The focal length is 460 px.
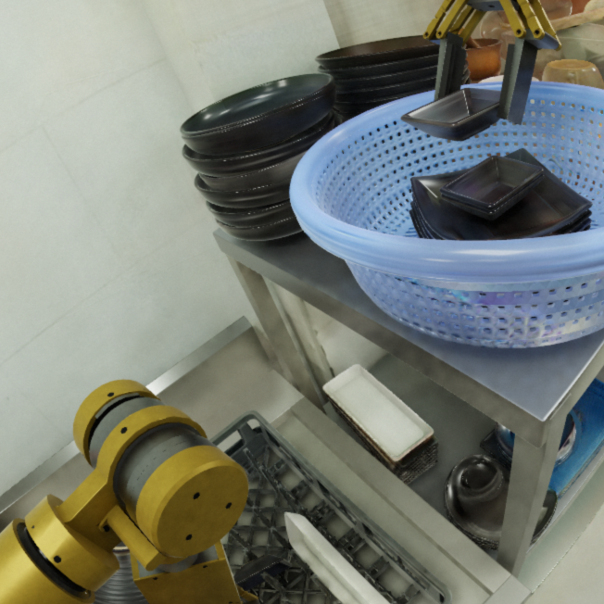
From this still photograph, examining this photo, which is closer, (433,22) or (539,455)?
(539,455)

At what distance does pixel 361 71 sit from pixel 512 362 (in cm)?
44.2

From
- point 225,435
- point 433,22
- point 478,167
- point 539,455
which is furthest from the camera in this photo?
point 225,435

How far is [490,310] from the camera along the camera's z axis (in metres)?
0.310

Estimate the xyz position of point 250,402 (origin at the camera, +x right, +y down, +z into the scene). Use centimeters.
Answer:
(-10.7, 20.9, 94.2)

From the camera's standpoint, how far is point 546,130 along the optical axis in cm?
49.6

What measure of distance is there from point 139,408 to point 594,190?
1.746ft

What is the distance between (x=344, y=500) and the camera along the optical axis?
61.4 centimetres

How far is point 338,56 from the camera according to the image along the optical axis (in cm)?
72.5

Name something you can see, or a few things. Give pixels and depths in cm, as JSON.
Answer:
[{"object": "dark grey dishwasher rack", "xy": [256, 445], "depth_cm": 83.4}, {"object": "blue plastic basket", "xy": [446, 286], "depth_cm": 30.9}, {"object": "small black rectangular dish", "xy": [456, 107], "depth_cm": 39.1}]

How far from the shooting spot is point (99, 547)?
0.221 m

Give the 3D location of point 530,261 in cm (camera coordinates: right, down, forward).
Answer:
(13.1, -2.5, 24.4)

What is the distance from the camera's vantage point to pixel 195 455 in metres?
0.212

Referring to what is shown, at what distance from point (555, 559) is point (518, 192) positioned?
115.2 cm

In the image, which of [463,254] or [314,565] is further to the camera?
[314,565]

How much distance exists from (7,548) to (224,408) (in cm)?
77.5

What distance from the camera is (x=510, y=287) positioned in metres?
0.285

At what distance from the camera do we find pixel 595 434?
0.758 meters
